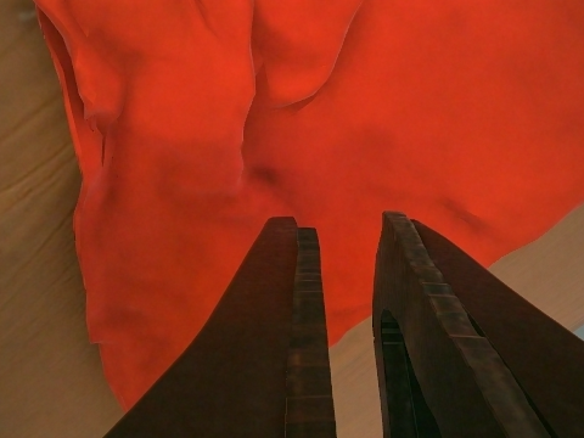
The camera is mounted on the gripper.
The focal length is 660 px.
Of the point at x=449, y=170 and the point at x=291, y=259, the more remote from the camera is the point at x=449, y=170.
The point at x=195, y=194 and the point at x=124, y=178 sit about 2 cm from each other.
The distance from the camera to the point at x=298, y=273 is 6 cm.
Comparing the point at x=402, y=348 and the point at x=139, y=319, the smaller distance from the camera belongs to the point at x=402, y=348.
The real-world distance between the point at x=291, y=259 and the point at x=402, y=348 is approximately 2 cm.
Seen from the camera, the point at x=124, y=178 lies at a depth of 16 cm.
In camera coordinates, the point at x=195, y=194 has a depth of 17 cm.
